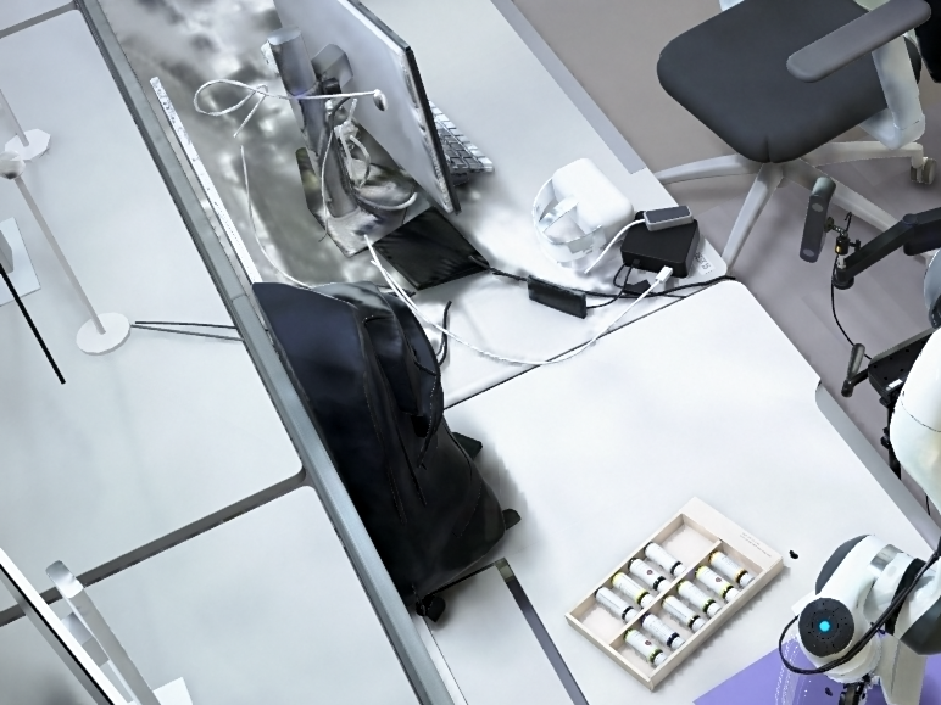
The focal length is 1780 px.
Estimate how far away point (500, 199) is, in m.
3.314
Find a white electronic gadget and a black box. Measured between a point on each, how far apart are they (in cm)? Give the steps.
White electronic gadget: at (588, 207), depth: about 314.4 cm
Black box: at (657, 249), depth: about 310.2 cm
Gap in the image plane: about 14.4 cm
Depth gap = 314.4 - 310.2 = 4.2 cm
Straight-line distance = sqrt(gap in the image plane^2 + depth gap^2) = sqrt(14.4^2 + 4.2^2) = 15.0 cm
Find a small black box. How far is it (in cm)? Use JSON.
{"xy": [569, 300], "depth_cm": 305.6}
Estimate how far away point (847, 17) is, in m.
3.960
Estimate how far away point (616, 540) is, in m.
2.744
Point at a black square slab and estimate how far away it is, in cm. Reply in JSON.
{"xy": [411, 253], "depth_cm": 322.7}
